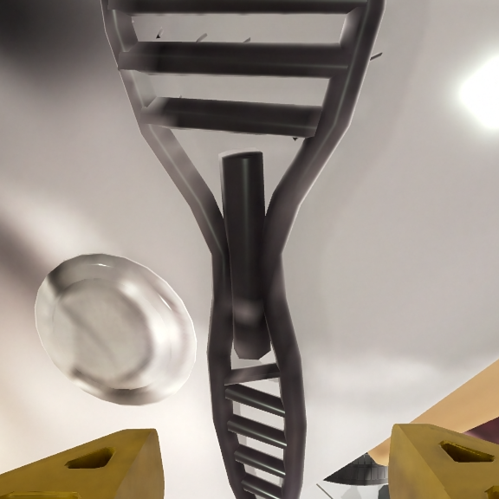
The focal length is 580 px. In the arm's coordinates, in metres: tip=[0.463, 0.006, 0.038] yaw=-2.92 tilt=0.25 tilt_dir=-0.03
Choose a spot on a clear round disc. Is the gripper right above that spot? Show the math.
Clear round disc: at (119, 325)
Going straight down, the gripper lands at: (325, 274)
Error right in the picture ≈ -0.060 m
Error up in the picture ≈ -0.019 m
Picture right, in the arm's axes = (cos(yaw), sin(yaw)) = (cos(-2.92), sin(-2.92)) = (-0.976, -0.220)
Picture up, in the arm's axes = (-sin(yaw), cos(yaw)) = (0.220, -0.976)
Move = error right × picture right + error up × picture up = -0.060 × (-0.976, -0.220) + (-0.019) × (0.220, -0.976) = (0.054, 0.032) m
New position = tip + move = (0.463, 0.006) + (0.054, 0.032) = (0.517, 0.038) m
Length of the move = √(0.054² + 0.032²) = 0.063 m
Lined up (within 0.02 m)? 0.063 ≥ 0.02, so no
